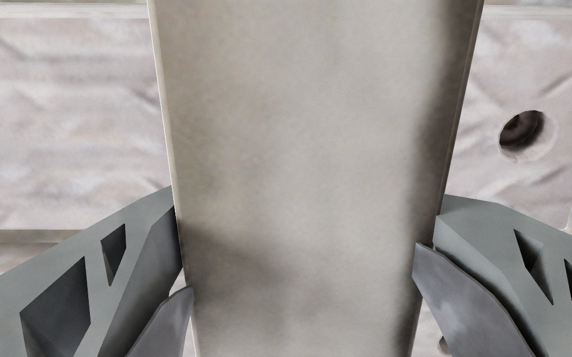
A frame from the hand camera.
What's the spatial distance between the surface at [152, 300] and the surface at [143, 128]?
7.8 cm

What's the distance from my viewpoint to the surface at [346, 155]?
6.8 cm

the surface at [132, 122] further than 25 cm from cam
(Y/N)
N

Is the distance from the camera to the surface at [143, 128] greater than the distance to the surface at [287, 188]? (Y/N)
Y

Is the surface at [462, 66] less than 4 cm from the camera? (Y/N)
N

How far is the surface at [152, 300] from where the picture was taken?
7.0 cm

